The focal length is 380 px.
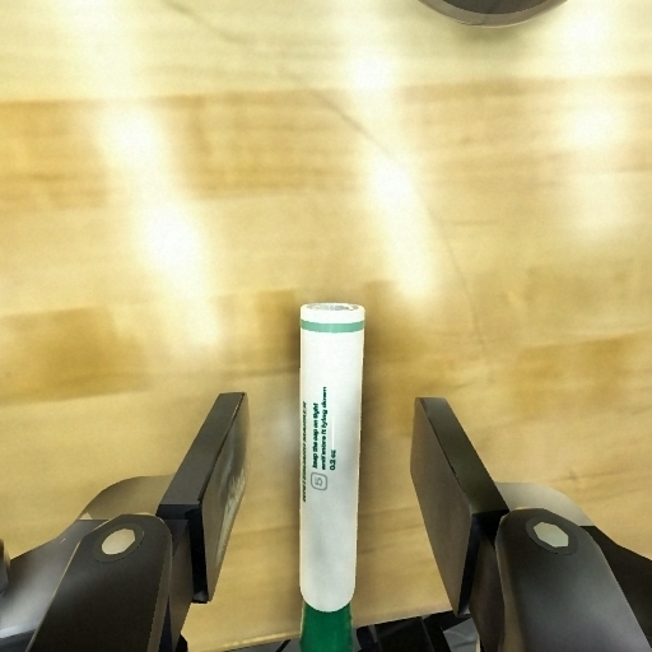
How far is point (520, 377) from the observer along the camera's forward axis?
12.6 cm

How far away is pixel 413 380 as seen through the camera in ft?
0.400

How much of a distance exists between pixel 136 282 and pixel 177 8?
7.0 cm

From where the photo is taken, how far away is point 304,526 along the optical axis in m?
0.112

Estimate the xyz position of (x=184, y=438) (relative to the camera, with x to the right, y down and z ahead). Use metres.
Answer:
(-0.044, 0.035, 0.117)

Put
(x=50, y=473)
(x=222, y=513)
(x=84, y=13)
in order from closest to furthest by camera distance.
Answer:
(x=222, y=513) < (x=84, y=13) < (x=50, y=473)

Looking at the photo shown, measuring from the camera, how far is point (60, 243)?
0.102 metres

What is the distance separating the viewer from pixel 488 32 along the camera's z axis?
10.4cm

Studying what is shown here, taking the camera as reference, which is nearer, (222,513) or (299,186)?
(222,513)

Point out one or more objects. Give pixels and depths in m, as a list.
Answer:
- whiteboard marker (321, 543): 0.109 m

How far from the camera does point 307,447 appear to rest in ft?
0.348

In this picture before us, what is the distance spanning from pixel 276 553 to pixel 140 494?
84 mm

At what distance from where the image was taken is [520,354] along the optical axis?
0.124m

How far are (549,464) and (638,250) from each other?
0.077 metres

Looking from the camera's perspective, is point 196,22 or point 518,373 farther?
point 518,373

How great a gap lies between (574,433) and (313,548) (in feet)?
0.318

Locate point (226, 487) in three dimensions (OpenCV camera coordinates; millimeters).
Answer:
(-19, 30, 70)

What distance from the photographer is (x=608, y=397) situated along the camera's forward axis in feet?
0.432
